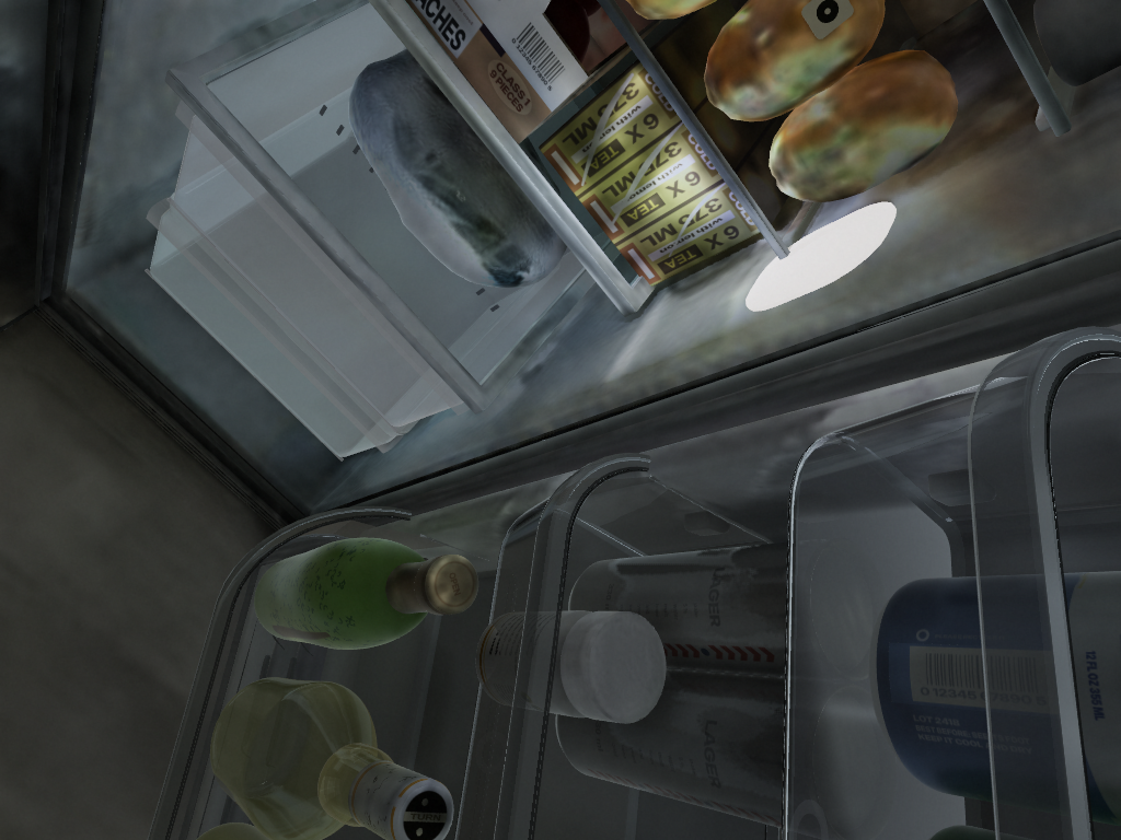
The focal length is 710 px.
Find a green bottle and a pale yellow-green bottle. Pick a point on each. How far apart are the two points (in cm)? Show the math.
Green bottle: at (305, 604), depth ≈ 42.1 cm
Pale yellow-green bottle: at (266, 731), depth ≈ 40.0 cm
Offset across the image ≈ 6.7 cm
Depth offset = 42.1 − 40.0 = 2.1 cm
Distance = √(offset across the image² + depth offset²) = √(6.7² + 2.1²) = 7.0 cm
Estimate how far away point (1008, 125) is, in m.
0.428
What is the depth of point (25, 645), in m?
0.941
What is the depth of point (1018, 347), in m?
0.248
